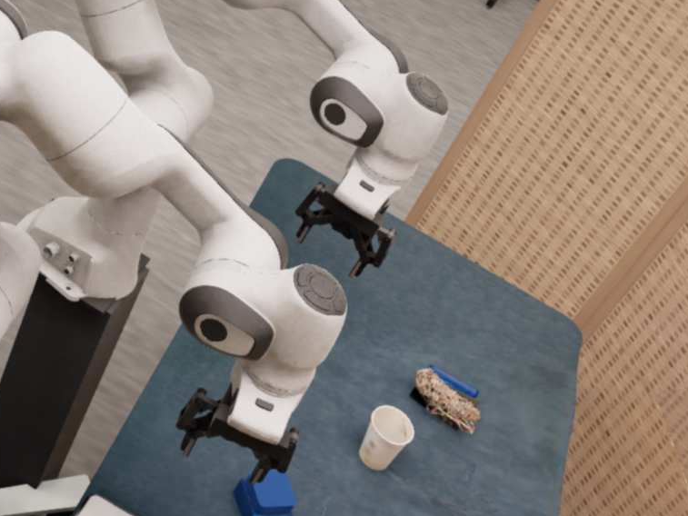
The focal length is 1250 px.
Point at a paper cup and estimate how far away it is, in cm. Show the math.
Position in the image: (397, 433)
Edges: (361, 459), (403, 413)
Size in the image = √((403 - 361)² + (459 - 413)²) = 62 px
Physical size ≈ 10.2 cm
Depth = focal length × physical size / size in the image = 1250 × 10.2 / 62 = 205.6 cm
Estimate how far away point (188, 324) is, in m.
1.390
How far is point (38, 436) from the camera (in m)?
2.295
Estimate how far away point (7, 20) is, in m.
1.340
